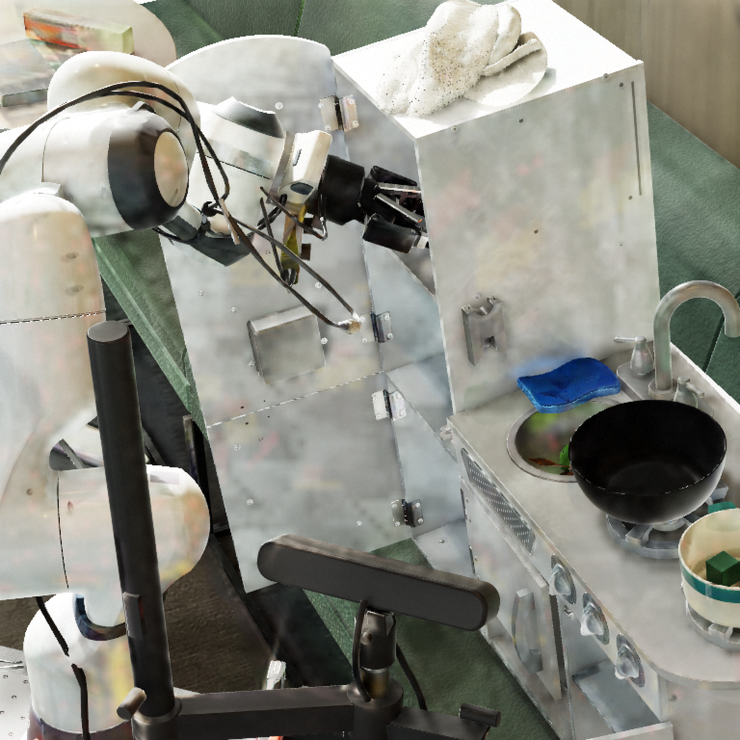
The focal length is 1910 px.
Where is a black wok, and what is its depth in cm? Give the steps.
Pixel: (610, 456)
Edge pixels: (569, 462), (724, 462)
Span in pixels = 724 − 569 = 155 px
Physical span ≈ 16.7 cm
Depth = focal length × physical span / span in pixels = 1910 × 16.7 / 155 = 205.8 cm
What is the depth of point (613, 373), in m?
2.318
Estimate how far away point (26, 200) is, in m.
1.662
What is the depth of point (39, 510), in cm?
166.0
